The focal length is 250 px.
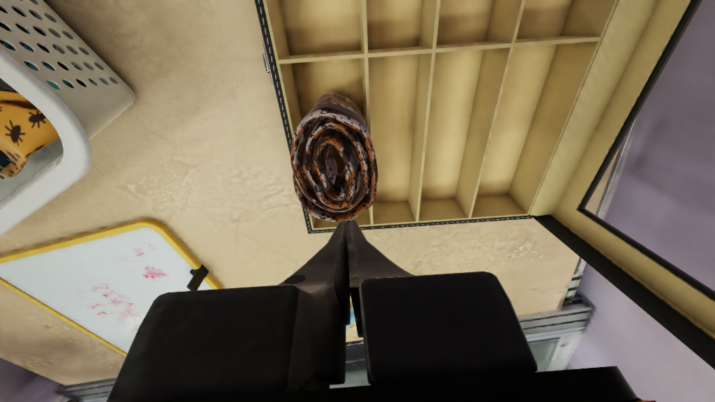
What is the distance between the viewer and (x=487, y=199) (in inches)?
11.67

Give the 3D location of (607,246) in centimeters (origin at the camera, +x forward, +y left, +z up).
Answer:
(21.9, -22.3, -4.1)

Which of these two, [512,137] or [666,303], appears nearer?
[666,303]

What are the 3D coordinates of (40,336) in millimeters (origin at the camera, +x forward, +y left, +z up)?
(459, 593, -253)

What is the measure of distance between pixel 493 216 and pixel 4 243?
63.3 centimetres

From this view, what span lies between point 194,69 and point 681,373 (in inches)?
26.47

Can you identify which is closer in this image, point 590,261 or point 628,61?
point 628,61

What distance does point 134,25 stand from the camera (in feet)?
0.676

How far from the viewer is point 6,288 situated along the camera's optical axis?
383mm

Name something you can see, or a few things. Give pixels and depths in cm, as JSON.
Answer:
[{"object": "dark rolled tie", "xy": [317, 163], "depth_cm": 19.4}, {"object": "white plastic basket", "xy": [106, 94], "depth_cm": 19.8}]

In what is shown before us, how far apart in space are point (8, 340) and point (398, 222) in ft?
2.532

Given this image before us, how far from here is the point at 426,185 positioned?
29.4cm

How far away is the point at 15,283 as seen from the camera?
1.200ft

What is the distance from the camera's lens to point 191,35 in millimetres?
211

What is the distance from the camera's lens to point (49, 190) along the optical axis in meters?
0.175

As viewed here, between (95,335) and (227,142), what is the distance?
49.5 cm

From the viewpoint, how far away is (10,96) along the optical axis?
179 mm
